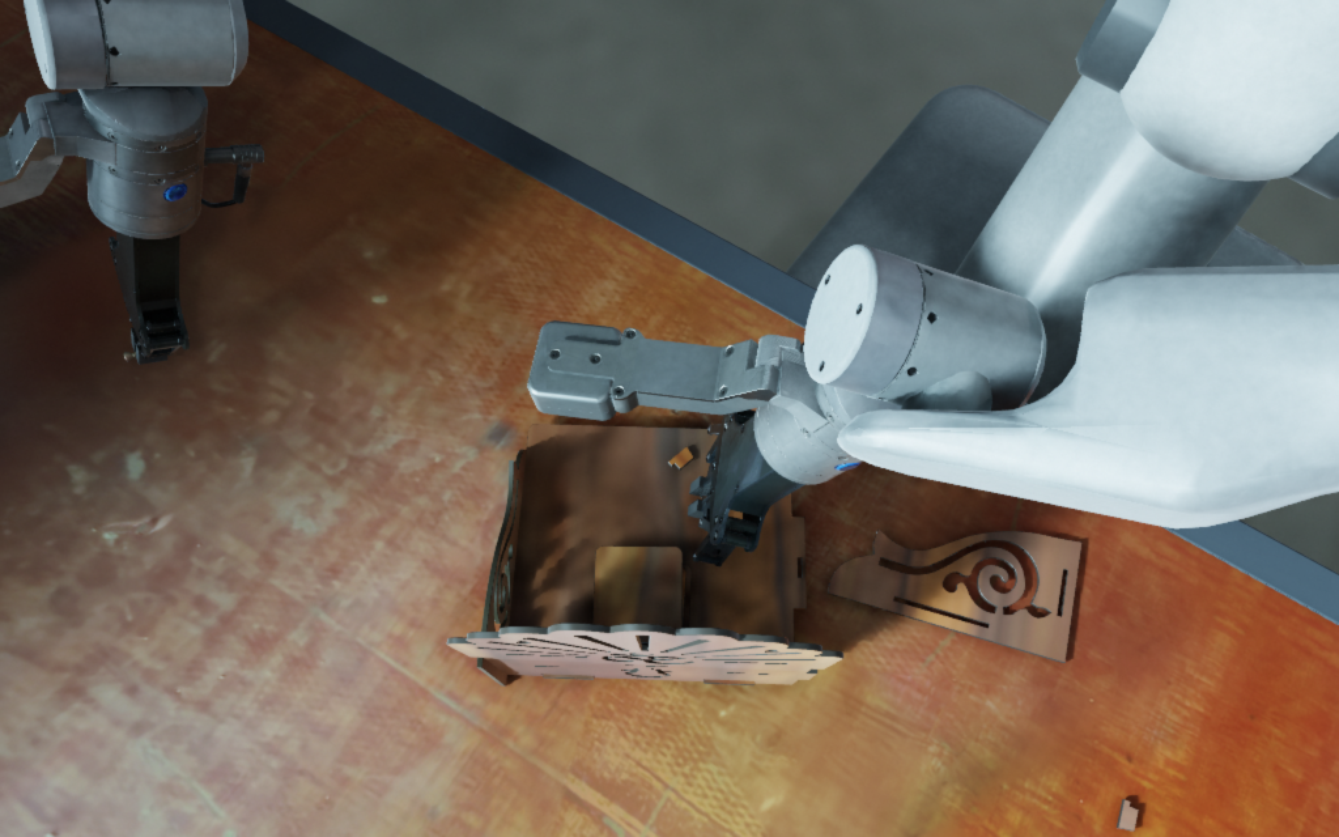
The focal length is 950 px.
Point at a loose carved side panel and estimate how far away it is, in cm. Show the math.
Location: (872, 586)
Opposite edges: (851, 559), (1073, 602)
Apparent size = √((1073 − 851)² + (602 − 559)²) = 226 px
Actual size ≈ 14.8 cm
Depth = focal length × actual size ÷ apparent size = 950 × 14.8 ÷ 226 = 62.2 cm
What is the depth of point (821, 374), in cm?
38.3
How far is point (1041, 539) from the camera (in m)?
0.645
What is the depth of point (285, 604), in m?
0.626
